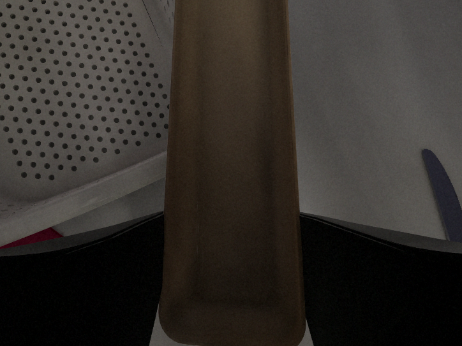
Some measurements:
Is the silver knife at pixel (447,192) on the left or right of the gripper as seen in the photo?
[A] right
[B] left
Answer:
A
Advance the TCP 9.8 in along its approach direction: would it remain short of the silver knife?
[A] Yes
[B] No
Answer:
B
